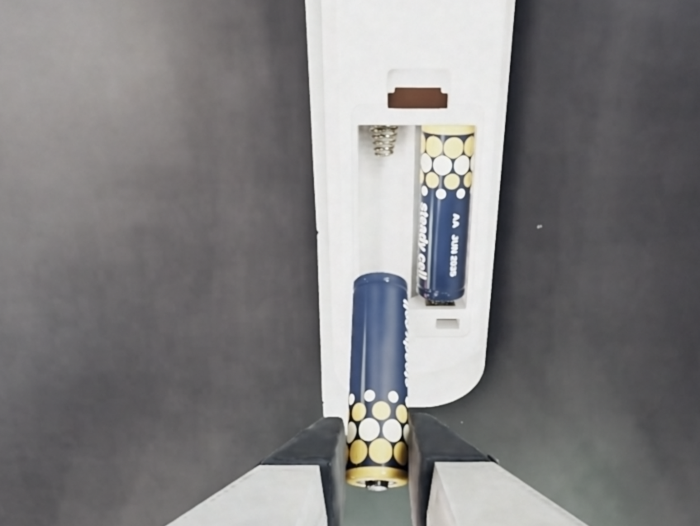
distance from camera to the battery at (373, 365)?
about 0.147 m
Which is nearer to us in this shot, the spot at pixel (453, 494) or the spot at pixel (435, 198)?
the spot at pixel (453, 494)
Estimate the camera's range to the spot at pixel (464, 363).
about 0.191 m
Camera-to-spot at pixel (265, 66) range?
about 0.180 m
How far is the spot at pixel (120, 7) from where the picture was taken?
about 0.176 m
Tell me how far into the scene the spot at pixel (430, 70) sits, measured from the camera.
about 0.162 m
